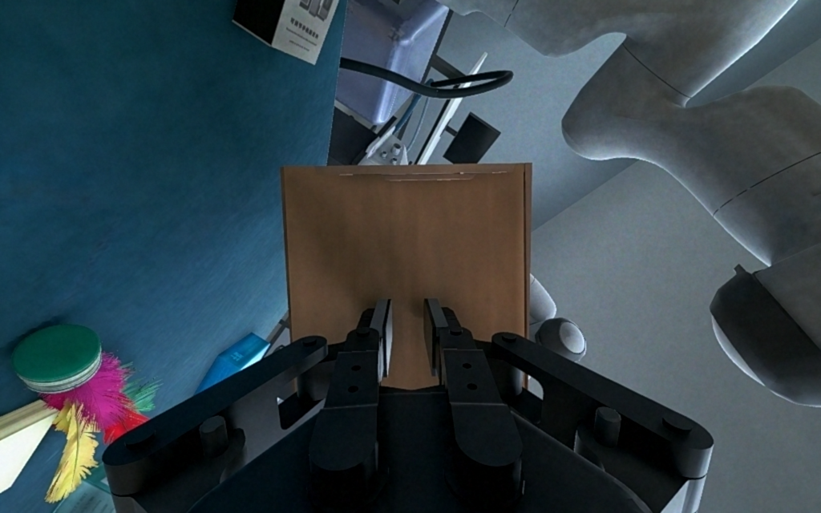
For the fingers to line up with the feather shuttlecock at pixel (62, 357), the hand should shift 9.0 inches to the left.
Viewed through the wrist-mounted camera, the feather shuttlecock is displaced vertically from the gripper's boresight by 1.7 inches down.
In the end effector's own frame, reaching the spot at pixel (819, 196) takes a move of 13.4 inches to the right, 2.4 inches up and 4.0 inches forward.
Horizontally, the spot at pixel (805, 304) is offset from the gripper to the right.
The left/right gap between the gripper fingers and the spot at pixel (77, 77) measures 6.3 inches to the left.
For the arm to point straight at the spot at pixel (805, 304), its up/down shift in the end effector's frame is 0.4 inches down.
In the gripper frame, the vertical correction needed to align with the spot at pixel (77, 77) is 4.7 inches up.
